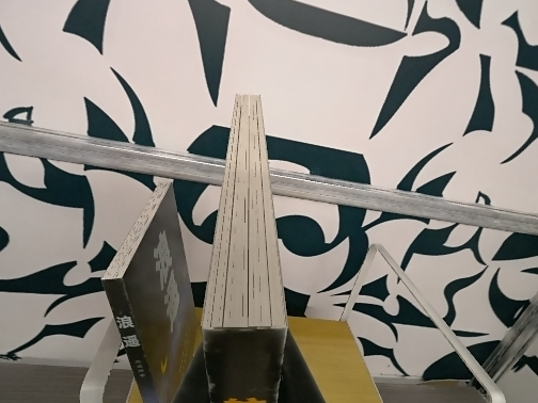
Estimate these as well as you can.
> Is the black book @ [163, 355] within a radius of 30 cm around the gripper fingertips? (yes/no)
yes
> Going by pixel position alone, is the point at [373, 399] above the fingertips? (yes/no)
no
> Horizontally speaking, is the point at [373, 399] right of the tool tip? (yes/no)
yes
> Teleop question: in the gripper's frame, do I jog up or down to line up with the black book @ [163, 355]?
down
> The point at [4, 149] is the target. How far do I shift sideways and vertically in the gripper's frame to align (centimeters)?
left 29.8 cm, down 2.6 cm
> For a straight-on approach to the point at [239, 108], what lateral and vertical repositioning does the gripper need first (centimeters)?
left 0.3 cm, up 6.0 cm
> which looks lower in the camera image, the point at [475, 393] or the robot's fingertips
the point at [475, 393]
